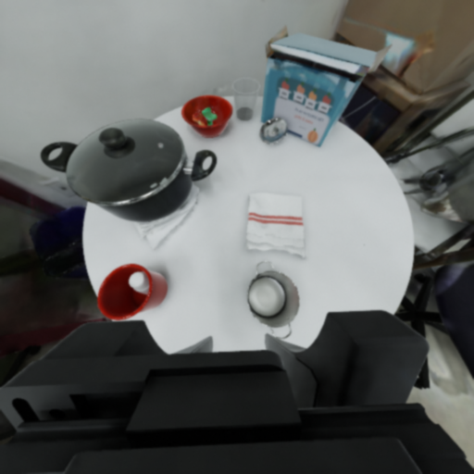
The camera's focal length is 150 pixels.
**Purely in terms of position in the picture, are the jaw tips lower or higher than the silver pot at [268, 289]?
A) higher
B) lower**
B

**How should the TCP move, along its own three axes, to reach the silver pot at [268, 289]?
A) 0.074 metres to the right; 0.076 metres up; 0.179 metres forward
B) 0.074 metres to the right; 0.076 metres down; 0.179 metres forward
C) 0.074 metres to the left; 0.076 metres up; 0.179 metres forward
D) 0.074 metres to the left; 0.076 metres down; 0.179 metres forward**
B

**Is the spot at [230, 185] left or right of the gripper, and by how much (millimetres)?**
13 millimetres to the left

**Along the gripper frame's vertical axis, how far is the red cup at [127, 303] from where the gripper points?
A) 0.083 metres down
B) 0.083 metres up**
A

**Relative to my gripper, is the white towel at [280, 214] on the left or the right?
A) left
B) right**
B

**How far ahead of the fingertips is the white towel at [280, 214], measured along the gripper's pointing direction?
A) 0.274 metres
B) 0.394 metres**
A

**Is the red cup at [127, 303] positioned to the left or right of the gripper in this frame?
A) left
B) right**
A

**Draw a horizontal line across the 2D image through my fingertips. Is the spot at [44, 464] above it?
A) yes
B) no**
B

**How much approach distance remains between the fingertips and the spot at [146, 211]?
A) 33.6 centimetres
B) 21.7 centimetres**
B

